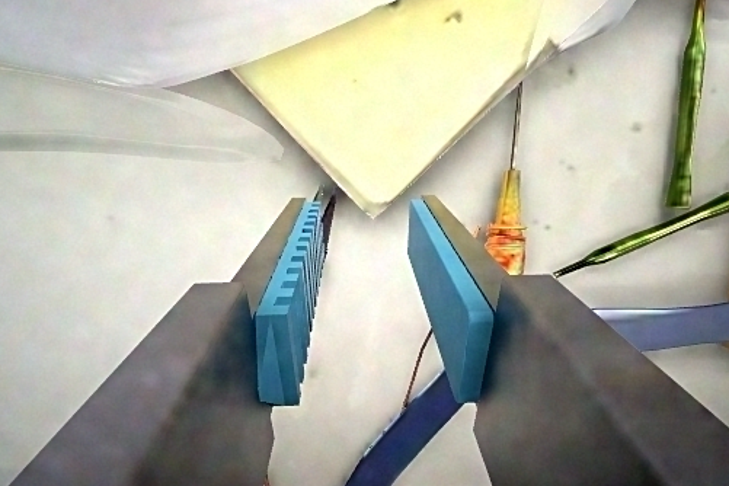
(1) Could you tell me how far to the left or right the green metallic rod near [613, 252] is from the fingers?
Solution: Right 12.9 centimeters
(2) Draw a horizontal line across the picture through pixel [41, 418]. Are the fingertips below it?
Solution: No
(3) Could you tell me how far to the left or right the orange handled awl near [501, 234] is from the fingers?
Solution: Right 6.6 centimeters
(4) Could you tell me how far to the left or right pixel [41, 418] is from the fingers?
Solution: Left 16.7 centimeters
